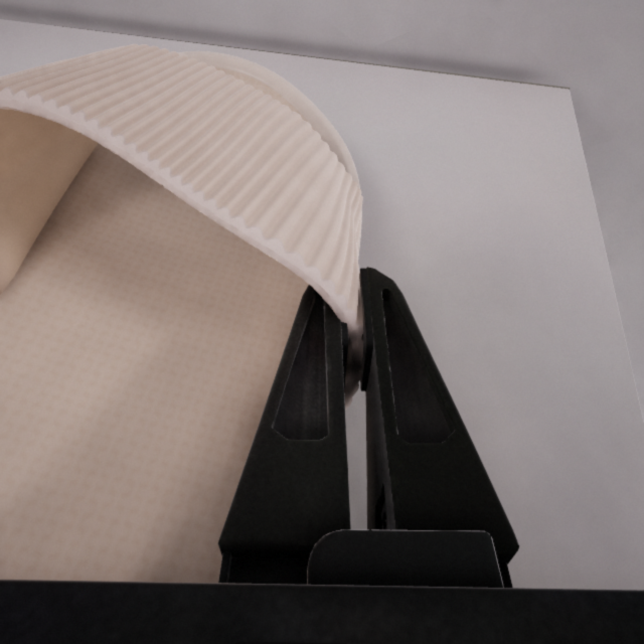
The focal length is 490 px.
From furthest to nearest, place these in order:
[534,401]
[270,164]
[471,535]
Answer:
[534,401] > [270,164] > [471,535]

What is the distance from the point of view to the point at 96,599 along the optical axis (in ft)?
0.133

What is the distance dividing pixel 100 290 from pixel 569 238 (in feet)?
0.619

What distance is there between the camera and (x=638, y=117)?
306mm

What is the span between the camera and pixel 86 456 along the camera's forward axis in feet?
0.347

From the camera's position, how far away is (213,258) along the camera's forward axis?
14.6 cm

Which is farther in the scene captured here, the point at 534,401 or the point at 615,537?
the point at 534,401

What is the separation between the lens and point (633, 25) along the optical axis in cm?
27.0

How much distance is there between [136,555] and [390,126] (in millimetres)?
240

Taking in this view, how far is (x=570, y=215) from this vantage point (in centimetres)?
22.4

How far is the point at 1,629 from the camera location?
3.9 centimetres

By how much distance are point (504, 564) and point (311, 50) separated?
0.323 meters

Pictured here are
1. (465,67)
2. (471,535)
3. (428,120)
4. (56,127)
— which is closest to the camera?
(471,535)

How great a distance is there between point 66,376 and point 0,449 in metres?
0.020

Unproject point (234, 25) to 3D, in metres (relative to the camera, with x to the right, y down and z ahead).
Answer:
(-0.055, -0.187, 0.311)

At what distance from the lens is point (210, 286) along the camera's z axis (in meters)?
0.138

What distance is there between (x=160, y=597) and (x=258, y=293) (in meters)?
0.105

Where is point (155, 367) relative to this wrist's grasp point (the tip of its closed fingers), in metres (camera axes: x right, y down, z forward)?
(-0.048, 0.021, 0.001)

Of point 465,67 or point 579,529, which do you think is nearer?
point 579,529

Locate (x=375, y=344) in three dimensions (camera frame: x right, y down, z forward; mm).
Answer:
(10, 4, 94)

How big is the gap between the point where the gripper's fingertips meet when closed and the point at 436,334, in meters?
0.071

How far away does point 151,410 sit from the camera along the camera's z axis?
11.5 cm

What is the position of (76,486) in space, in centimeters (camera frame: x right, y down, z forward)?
(-5.1, 3.4, 10.2)

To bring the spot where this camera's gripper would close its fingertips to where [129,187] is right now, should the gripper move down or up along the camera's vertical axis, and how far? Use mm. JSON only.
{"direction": "up", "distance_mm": 31}

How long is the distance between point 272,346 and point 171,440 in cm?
3.5

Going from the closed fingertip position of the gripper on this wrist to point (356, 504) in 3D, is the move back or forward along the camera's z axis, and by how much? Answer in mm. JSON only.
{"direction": "forward", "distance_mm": 21}

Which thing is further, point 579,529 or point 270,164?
point 579,529
